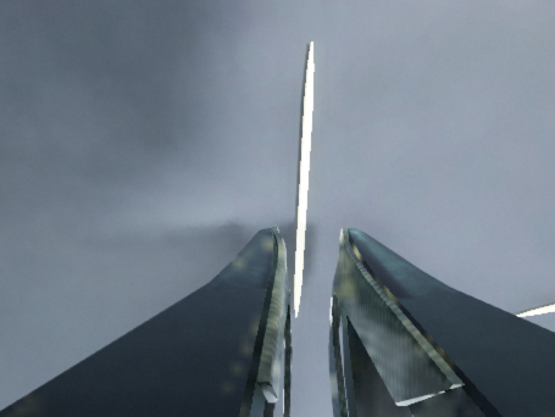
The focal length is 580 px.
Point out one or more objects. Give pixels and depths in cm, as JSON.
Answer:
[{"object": "toothpick", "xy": [301, 216], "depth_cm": 11.5}]

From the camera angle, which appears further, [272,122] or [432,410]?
[272,122]

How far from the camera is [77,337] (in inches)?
5.19

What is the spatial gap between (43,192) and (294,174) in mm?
49

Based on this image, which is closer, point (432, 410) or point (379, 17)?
point (432, 410)

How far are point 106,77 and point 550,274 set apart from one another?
0.333 feet

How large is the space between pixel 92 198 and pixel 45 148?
13 mm

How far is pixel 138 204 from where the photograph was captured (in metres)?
0.115

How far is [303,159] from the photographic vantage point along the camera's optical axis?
10.9cm

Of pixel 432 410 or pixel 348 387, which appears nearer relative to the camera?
pixel 432 410

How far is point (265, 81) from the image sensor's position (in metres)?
0.103

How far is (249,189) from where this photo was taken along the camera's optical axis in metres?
0.114

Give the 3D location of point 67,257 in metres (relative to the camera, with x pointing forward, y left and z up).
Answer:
(0.120, 0.044, -0.010)

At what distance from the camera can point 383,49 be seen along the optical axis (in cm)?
10.1

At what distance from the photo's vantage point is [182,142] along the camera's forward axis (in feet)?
0.354

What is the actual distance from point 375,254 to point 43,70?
0.213ft

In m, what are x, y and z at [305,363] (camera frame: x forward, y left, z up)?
(0.139, -0.007, -0.037)

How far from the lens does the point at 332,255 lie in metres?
0.123
